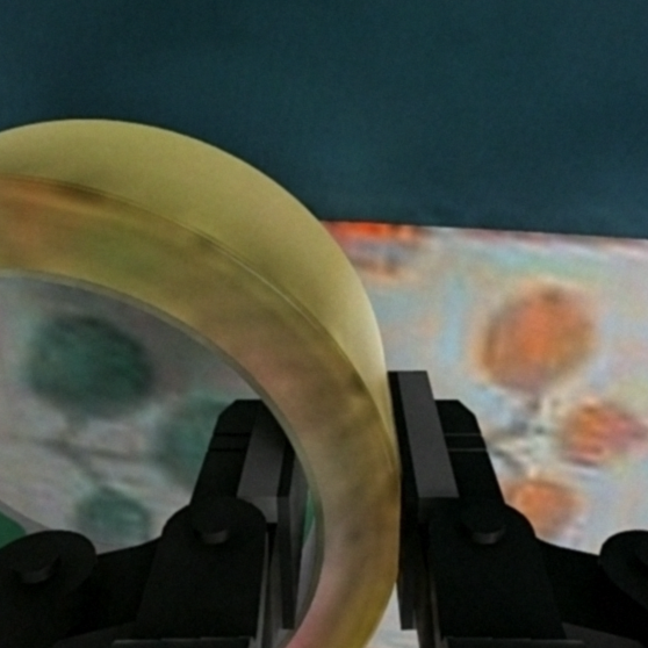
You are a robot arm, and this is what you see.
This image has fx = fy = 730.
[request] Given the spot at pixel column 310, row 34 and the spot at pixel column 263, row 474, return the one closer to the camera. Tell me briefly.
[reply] Looks like the spot at pixel column 263, row 474.
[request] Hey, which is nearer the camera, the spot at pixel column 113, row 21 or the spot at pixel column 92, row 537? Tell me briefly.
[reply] The spot at pixel column 113, row 21 is closest.
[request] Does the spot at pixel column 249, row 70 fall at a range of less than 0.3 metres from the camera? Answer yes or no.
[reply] Yes.
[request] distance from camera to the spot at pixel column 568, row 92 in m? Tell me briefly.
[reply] That's 0.151 metres.
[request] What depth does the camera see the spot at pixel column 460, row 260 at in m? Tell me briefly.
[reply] About 0.167 metres.
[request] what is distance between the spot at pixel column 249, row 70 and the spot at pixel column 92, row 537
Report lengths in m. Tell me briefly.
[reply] roughly 0.132 metres
